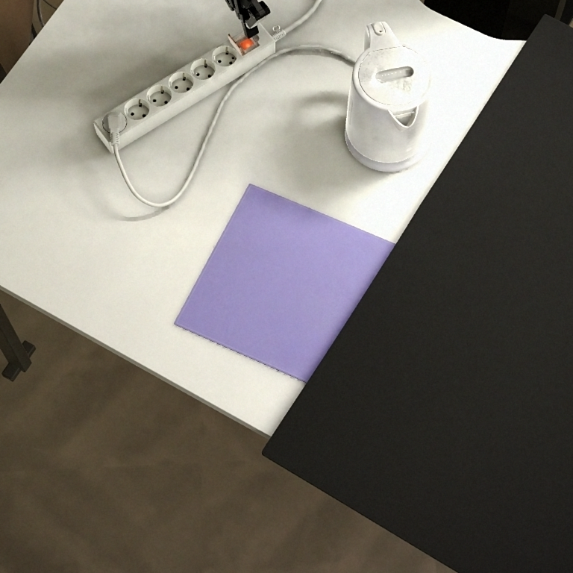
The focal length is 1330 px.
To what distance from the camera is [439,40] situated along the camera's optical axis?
7.195ft

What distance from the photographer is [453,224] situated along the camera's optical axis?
2.048m

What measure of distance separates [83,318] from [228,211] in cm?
28.1

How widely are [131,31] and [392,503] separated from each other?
0.899 meters

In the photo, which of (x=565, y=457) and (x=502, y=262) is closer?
(x=565, y=457)

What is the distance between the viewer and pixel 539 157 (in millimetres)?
2095

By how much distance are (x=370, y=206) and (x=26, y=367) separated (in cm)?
97.1

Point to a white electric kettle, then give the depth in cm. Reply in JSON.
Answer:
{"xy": [402, 77], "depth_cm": 195.3}

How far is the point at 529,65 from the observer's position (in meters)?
2.161

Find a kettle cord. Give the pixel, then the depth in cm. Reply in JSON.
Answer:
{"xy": [250, 71], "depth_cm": 216.5}

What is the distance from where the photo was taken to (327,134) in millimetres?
2124

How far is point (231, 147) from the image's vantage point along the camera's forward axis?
2117 mm

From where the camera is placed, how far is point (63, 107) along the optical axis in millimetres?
2148

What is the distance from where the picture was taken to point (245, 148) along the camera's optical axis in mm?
2115

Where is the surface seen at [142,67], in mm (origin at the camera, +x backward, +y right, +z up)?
(-2177, -237, 359)

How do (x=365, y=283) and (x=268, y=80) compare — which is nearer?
(x=365, y=283)

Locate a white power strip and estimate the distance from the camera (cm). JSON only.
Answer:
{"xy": [179, 88], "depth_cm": 213.3}

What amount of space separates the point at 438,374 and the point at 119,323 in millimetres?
484

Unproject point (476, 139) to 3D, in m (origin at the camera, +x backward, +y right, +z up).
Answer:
(-2.107, 0.302, 0.233)

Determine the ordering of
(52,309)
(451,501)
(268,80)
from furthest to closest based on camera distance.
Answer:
1. (268,80)
2. (52,309)
3. (451,501)
